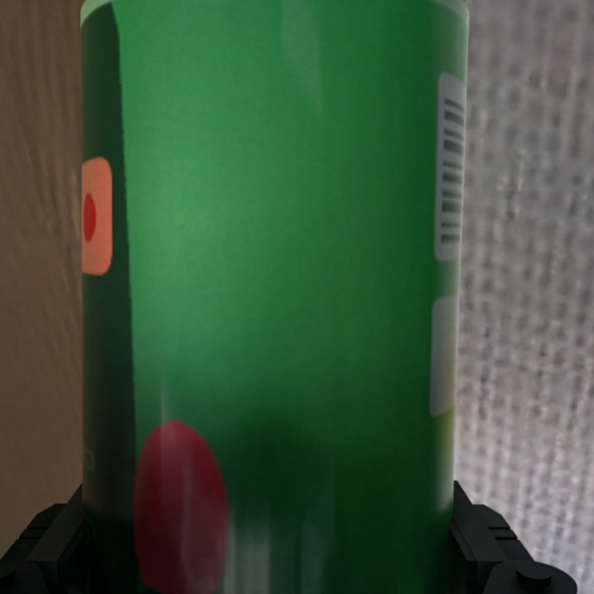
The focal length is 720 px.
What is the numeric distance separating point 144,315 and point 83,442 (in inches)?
1.29

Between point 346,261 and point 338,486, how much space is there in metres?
0.033

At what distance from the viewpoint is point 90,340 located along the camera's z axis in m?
0.118

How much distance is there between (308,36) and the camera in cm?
10.0

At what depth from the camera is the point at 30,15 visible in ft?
0.609

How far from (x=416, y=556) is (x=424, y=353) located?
0.033 metres

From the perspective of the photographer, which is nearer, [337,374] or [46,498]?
[337,374]

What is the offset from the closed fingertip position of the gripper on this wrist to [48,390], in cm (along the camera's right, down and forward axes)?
(-6.7, -2.0, 6.0)

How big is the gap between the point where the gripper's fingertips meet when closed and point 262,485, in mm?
48

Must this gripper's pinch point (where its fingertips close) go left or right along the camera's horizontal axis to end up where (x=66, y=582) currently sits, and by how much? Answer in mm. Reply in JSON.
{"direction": "left", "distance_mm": 30}

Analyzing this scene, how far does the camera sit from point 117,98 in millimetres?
108

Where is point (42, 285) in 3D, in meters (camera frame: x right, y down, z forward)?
(-0.071, -0.003, 0.200)

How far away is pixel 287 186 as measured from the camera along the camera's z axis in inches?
3.97

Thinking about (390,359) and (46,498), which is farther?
(46,498)

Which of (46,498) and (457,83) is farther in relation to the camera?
(46,498)

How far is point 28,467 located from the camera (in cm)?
20.4

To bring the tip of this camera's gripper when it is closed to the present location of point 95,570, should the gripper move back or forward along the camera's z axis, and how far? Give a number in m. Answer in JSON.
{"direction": "back", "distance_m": 0.028}

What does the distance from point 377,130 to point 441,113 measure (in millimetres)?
14

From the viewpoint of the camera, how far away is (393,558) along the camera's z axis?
0.111 meters

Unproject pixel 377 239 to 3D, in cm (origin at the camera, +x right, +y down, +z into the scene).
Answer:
(1.2, -0.8, 10.5)

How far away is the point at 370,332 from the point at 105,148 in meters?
0.050

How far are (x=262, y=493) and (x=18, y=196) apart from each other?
0.401ft

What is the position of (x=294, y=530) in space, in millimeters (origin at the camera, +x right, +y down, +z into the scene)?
(0, 34, 105)

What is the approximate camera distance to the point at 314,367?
10.3cm

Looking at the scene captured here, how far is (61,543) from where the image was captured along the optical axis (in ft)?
0.380
